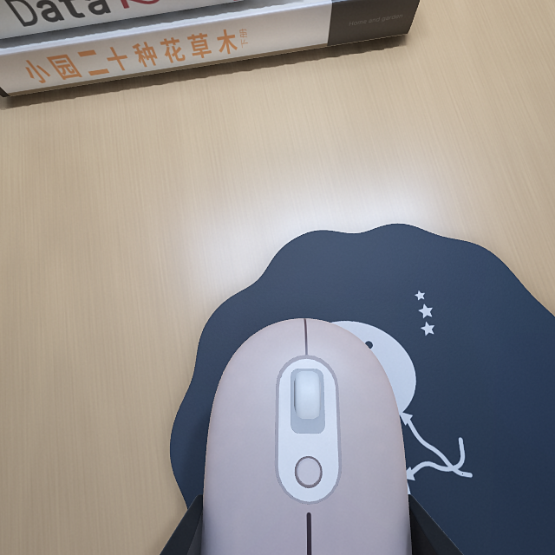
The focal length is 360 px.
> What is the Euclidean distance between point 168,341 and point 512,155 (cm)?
22.4 centimetres
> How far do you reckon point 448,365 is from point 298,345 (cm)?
10.9 centimetres
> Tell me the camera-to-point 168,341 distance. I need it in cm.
18.9 centimetres
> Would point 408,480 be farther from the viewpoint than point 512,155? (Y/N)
N
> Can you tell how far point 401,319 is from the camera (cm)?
18.6 centimetres
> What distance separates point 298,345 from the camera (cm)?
10.9 centimetres
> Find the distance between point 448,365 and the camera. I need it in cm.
18.0 centimetres
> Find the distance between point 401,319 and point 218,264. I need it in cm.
10.3 centimetres
